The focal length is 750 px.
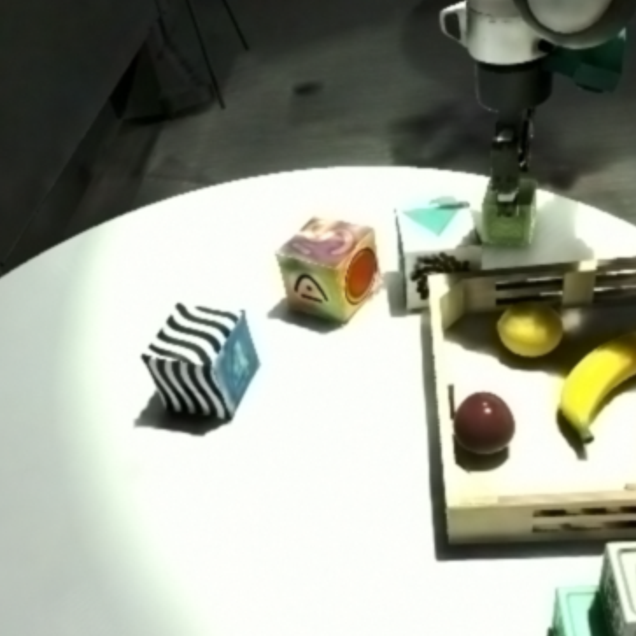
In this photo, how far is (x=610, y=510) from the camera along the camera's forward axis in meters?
0.56

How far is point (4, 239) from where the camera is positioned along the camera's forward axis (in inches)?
69.84

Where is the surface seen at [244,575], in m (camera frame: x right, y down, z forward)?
(-0.060, 0.213, 0.602)

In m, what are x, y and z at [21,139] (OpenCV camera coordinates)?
(-0.740, -0.441, 1.892)

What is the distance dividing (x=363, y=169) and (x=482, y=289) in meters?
0.35

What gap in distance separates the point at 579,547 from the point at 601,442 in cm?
10.3

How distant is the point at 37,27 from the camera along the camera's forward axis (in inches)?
79.62

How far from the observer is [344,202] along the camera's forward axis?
3.246 ft

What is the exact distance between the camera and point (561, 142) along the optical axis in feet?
7.82

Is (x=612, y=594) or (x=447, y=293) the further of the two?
(x=447, y=293)

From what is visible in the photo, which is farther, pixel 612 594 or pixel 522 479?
pixel 522 479

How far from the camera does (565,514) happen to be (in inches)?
22.06

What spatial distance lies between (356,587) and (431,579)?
5.9cm

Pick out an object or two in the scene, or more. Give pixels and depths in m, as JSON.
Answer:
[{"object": "yellow banana", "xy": [635, 353], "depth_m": 0.663}, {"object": "striped block", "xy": [205, 349], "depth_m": 0.696}]

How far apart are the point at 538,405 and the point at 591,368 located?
5.7 centimetres

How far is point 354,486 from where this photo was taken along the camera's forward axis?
651mm

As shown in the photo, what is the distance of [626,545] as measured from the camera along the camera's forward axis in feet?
1.50
